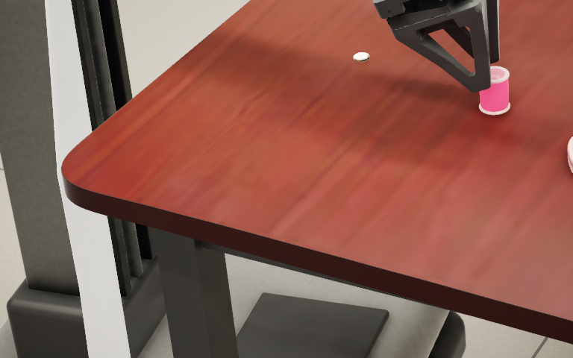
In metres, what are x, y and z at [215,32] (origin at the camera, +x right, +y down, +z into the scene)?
(-0.057, -0.116, 1.514)

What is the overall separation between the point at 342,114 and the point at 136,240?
25.84 inches

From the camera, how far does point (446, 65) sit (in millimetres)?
1338

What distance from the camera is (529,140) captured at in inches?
52.64

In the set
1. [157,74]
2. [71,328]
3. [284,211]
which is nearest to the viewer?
[284,211]

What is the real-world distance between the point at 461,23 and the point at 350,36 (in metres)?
0.198

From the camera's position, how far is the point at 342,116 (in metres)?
1.388

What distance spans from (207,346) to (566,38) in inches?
14.16

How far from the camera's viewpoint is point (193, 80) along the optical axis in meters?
1.454

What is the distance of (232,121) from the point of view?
1.397 metres

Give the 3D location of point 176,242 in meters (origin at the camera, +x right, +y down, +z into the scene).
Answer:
(-0.079, 0.045, 1.369)

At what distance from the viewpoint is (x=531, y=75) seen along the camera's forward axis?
55.57 inches

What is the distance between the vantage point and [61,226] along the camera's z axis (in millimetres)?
1962

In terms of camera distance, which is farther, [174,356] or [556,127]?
[174,356]

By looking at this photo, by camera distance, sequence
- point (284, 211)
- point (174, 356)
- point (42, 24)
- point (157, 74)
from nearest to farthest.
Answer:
point (284, 211) < point (174, 356) < point (42, 24) < point (157, 74)

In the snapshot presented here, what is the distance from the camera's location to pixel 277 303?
6.874 feet

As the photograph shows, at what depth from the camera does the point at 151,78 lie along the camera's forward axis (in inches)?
116.80

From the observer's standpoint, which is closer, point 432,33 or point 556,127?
point 556,127

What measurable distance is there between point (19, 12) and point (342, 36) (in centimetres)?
45.4

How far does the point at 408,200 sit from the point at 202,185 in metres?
0.147

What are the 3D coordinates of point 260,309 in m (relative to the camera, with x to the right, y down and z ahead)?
(-0.029, 0.143, 2.089)

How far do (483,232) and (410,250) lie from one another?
0.050 metres

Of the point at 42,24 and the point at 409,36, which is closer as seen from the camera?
the point at 409,36
